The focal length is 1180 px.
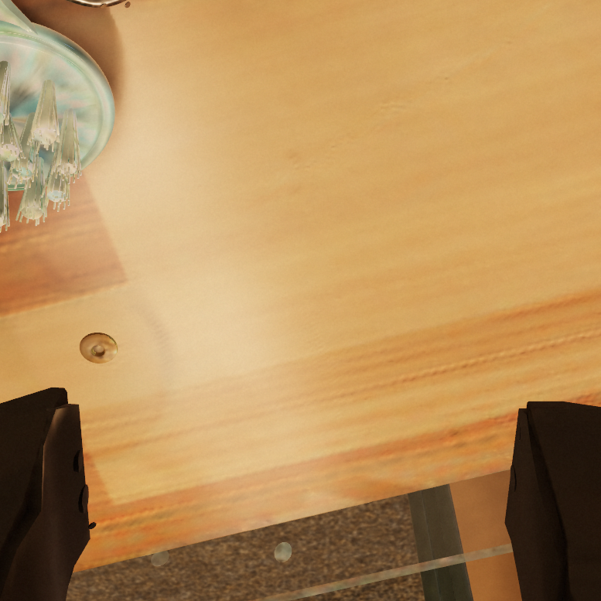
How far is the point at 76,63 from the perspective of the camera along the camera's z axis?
207 mm

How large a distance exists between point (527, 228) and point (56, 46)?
104mm

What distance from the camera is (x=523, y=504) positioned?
142 mm

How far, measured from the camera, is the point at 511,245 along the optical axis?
0.25m

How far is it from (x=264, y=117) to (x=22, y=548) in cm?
12.6

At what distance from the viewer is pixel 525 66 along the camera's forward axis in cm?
22.5

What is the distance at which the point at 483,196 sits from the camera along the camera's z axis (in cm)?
24.1

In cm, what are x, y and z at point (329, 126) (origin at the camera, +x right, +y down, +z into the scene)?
(0.6, -3.4, 23.1)

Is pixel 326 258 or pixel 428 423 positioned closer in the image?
pixel 326 258

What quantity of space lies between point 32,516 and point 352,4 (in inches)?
4.94

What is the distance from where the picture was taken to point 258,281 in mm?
251

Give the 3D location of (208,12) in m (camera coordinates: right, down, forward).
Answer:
(-0.017, -0.053, 0.217)

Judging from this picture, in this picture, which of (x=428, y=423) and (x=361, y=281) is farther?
(x=428, y=423)

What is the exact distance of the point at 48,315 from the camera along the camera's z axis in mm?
254

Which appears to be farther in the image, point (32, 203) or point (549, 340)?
point (549, 340)

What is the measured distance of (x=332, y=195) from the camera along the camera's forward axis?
24.0 cm

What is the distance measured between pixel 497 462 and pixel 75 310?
4.20 inches
